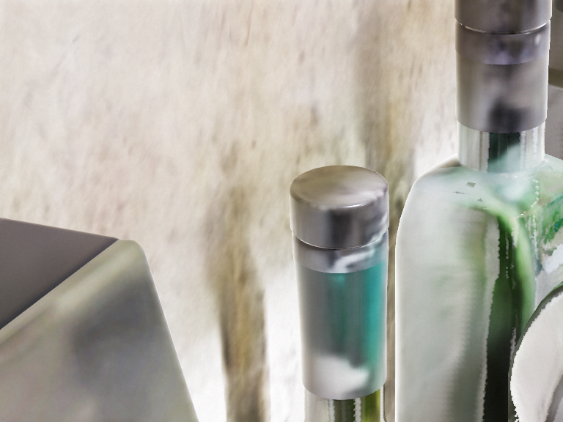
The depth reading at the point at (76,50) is 63.4 cm.
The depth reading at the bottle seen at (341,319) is 70.5 cm.
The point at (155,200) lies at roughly 69.0 cm from the camera.
